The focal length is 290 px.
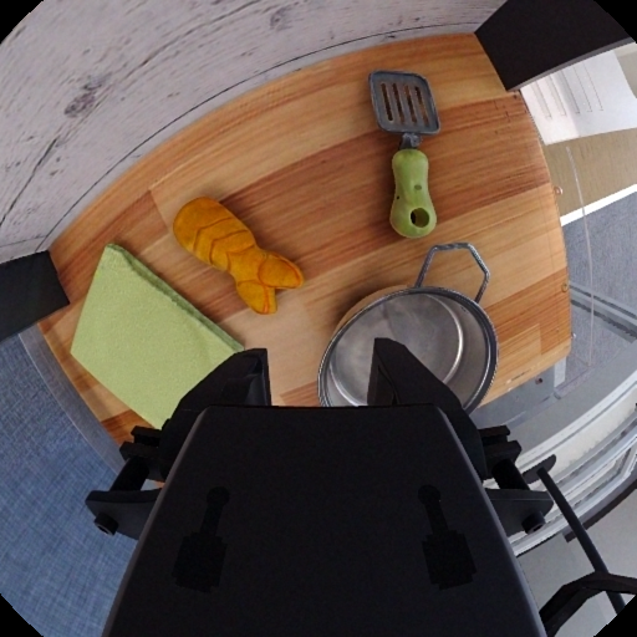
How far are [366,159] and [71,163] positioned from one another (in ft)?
0.484

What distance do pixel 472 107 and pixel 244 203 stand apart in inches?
5.62

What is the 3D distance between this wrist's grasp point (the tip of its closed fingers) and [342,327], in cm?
3.7

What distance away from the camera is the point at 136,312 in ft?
0.515

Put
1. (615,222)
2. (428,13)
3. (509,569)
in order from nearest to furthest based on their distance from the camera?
(509,569)
(428,13)
(615,222)

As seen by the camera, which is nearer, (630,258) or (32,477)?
(32,477)

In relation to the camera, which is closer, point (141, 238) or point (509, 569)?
point (509, 569)

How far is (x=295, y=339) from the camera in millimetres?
169

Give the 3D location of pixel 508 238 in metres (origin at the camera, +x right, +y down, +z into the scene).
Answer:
(0.116, -0.049, 0.147)

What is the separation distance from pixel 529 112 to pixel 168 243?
0.780 ft

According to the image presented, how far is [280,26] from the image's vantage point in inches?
2.82

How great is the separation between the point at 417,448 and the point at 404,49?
188 mm

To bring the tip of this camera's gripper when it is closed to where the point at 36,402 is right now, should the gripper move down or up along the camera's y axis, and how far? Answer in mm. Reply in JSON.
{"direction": "down", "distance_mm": 60}

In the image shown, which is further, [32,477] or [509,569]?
[32,477]

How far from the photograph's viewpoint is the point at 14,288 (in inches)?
4.36

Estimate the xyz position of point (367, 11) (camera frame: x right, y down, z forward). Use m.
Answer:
(0.021, -0.132, 0.073)

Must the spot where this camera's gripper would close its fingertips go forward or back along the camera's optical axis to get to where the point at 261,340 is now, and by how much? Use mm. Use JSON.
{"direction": "forward", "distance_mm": 69}

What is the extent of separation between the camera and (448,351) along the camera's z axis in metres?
0.171

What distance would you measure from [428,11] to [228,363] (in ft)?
0.595

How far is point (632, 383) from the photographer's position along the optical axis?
202 mm

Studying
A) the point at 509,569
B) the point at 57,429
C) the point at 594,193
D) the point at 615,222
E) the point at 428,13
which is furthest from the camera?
the point at 615,222

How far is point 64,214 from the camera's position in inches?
4.84

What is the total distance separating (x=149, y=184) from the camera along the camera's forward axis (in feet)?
0.443

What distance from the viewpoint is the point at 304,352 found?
172mm

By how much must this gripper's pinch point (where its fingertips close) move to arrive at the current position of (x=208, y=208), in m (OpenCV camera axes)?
(-0.053, -0.075, 0.024)

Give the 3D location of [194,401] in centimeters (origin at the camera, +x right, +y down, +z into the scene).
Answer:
(-3.0, 2.0, 6.5)

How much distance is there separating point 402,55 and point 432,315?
0.510ft
